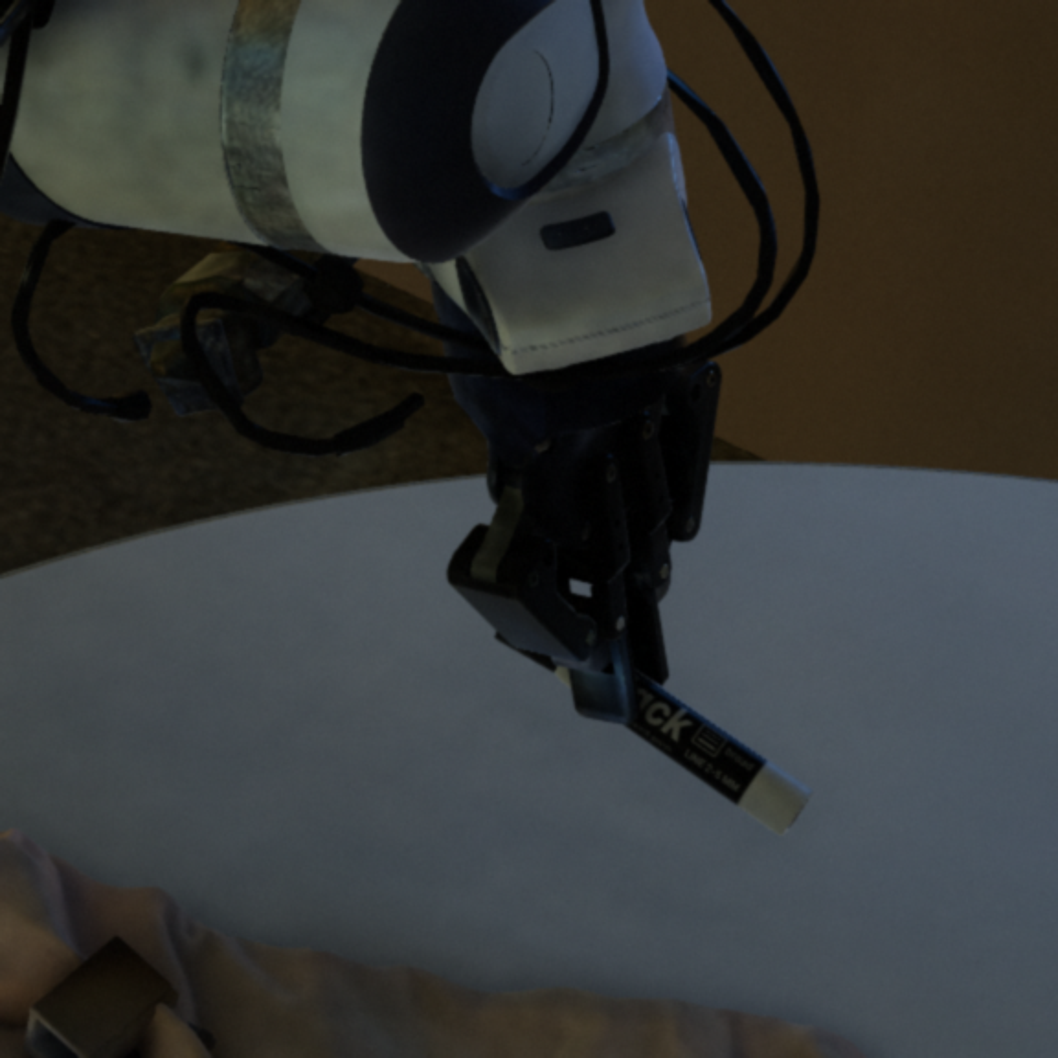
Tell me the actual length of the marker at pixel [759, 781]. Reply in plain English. Best guess, 0.2 feet.
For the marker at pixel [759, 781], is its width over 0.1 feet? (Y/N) N
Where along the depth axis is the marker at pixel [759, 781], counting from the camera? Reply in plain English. Estimated at 5.4 feet.
